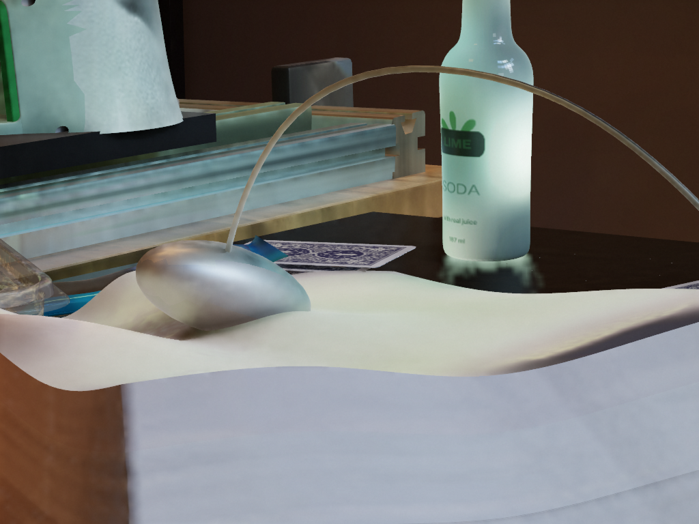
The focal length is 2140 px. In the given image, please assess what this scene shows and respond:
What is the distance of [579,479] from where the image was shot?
1.473 feet

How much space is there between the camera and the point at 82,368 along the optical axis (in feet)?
1.507

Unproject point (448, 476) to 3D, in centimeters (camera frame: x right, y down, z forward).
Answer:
(2.0, 4.4, 43.6)

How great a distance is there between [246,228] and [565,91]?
5.010ft

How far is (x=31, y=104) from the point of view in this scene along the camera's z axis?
133.5cm

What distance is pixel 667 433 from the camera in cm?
46.0

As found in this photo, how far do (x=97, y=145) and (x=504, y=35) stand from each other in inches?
13.72

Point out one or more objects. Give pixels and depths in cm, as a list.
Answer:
- playing card [327,249]: 106.4 cm

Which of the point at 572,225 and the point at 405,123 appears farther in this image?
the point at 572,225

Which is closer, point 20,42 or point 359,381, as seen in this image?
point 359,381

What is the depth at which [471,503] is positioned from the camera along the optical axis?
43.6 centimetres

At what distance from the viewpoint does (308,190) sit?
58.59 inches

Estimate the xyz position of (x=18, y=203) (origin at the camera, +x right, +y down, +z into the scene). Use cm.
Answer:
(-19.4, -3.4, 125.2)

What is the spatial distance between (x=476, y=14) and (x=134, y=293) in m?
0.537

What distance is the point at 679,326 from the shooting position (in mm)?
469

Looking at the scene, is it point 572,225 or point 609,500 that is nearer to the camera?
point 609,500

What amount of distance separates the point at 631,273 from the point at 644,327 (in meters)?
0.592

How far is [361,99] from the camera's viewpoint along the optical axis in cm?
304.3
